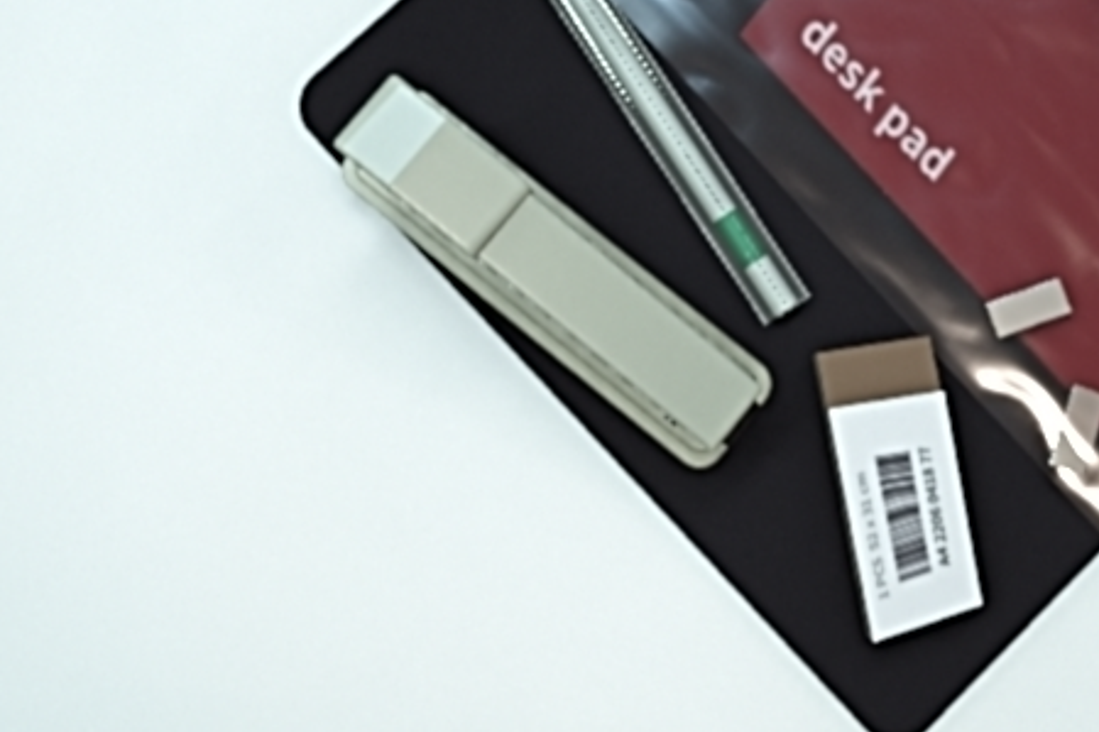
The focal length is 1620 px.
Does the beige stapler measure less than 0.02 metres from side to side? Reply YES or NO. NO
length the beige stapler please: 0.149 metres
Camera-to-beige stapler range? 0.474 metres
